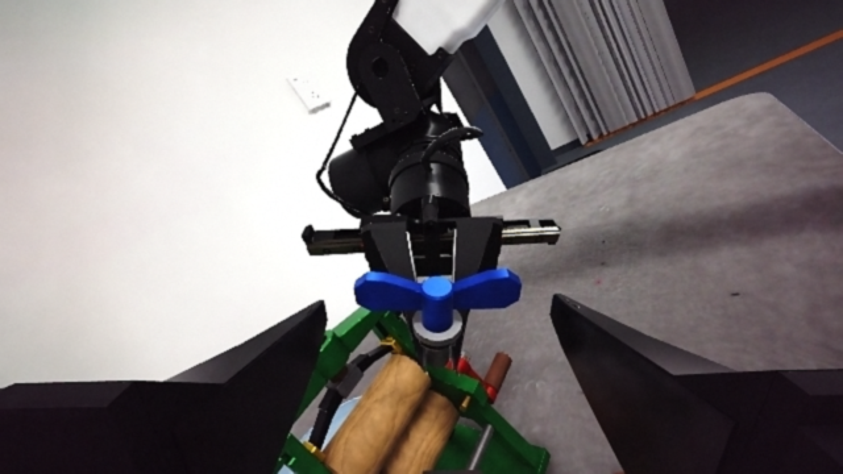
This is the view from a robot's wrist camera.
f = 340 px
Prompt: Should the end effector go left or right so it's aligned with the black curved bracket? Reply in plain English.
Response: The black curved bracket? left.

Prompt: What is the forward (approach-axis) distance from the jaw tips to the roller at (373, 423)? Reply in plain English.
Response: It's 0.060 meters.

Prompt: Which is closer to the manipulator's fingertips, the screw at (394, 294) or point (771, 323)? Reply in plain English.
Response: The screw is nearest.

